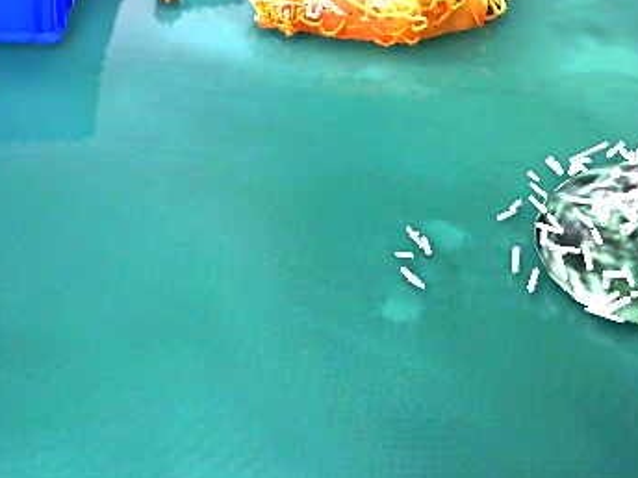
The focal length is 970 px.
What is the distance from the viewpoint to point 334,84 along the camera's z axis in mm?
1089

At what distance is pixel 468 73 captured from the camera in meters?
1.12

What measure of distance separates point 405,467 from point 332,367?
0.351ft

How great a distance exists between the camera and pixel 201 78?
3.548ft

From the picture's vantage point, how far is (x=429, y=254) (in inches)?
36.58

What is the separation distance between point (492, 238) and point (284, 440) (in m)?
0.29

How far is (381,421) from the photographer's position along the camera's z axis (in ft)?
2.66

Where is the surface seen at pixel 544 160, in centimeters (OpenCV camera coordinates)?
(24.2, -8.4, 102.5)

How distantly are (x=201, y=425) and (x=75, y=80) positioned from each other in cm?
45.0

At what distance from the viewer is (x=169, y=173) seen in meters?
0.98

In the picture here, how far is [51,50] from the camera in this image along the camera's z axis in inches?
43.22

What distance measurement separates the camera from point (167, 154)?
3.279 ft

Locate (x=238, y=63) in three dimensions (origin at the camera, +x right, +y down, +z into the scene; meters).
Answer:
(-0.092, -0.200, 1.102)

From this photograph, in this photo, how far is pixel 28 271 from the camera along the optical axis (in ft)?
2.93

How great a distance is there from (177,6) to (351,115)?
0.28m

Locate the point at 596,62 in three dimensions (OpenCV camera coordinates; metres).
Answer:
(0.338, -0.215, 1.146)
